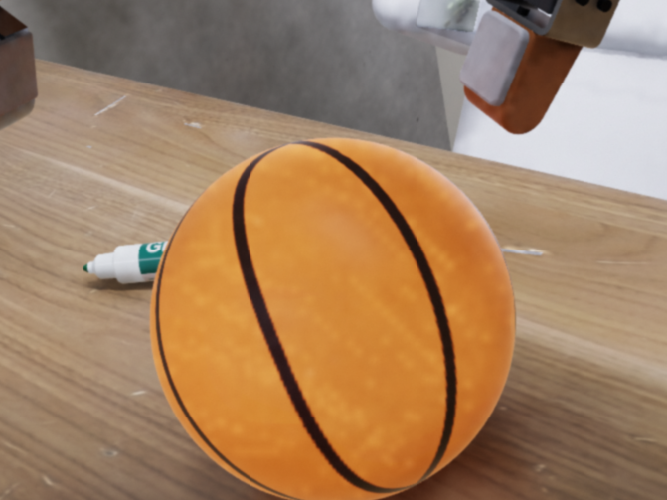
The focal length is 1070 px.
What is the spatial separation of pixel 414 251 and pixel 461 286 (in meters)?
0.018

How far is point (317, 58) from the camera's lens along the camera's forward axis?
1.598 metres

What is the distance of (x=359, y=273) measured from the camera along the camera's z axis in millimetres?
289

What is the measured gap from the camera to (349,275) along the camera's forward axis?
0.288m

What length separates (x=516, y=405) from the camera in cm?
38.1

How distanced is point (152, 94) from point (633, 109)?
1.144 ft

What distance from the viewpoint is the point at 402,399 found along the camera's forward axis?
0.292 m

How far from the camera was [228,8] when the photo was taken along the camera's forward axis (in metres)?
1.458

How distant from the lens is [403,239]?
0.969ft

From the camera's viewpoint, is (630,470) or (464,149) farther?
(464,149)

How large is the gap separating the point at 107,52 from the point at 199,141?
0.751 m

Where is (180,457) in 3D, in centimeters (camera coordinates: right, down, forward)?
(-5.6, 7.6, 39.1)

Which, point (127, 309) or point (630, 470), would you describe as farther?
point (127, 309)

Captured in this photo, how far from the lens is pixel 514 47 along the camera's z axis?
1.014 feet

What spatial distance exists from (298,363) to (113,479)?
5.26 inches

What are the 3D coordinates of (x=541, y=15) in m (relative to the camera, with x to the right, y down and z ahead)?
(0.064, -0.072, 0.327)

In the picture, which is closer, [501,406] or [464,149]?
[501,406]
